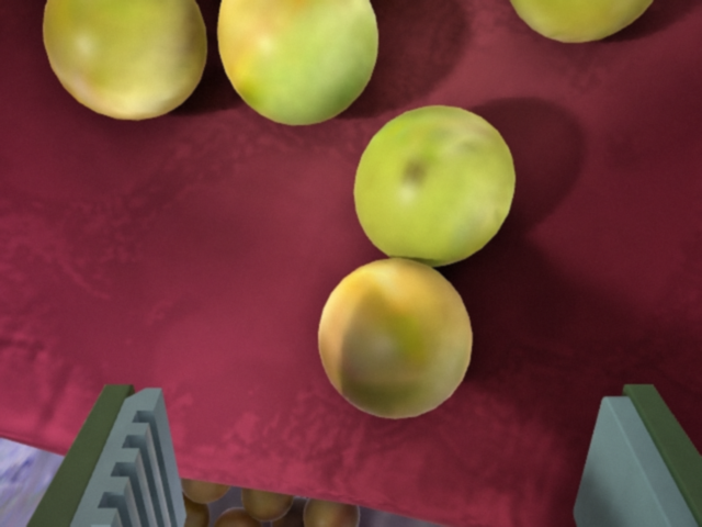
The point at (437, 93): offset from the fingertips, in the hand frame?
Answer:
right 16 mm, then up 24 mm, then forward 88 mm
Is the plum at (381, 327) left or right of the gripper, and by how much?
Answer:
right 2 mm
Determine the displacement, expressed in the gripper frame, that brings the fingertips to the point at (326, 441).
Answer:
left 9 mm, then down 39 mm, then forward 41 mm
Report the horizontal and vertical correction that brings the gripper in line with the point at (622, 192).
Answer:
right 56 mm, then up 7 mm
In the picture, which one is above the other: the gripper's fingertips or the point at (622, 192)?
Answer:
the point at (622, 192)
